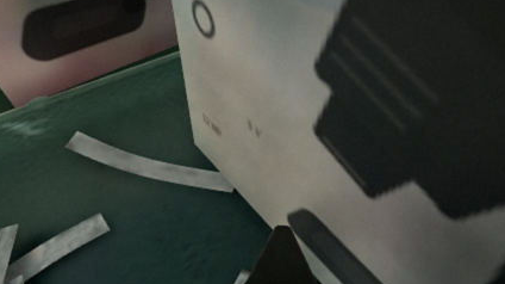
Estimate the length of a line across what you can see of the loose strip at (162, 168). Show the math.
True size ≈ 8.2 cm
Endpoints: (68, 142), (233, 189)
Size in the image = √((233 − 68)² + (189 − 142)²) = 172 px
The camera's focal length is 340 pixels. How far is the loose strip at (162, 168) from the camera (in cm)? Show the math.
Distance from the camera = focal length × true size / size in the image = 340 × 8.2 / 172 = 16.2 cm
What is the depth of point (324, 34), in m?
0.073
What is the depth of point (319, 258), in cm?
12.5
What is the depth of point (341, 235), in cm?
10.6
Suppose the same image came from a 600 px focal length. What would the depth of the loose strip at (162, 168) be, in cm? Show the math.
Distance from the camera = focal length × true size / size in the image = 600 × 8.2 / 172 = 28.6 cm
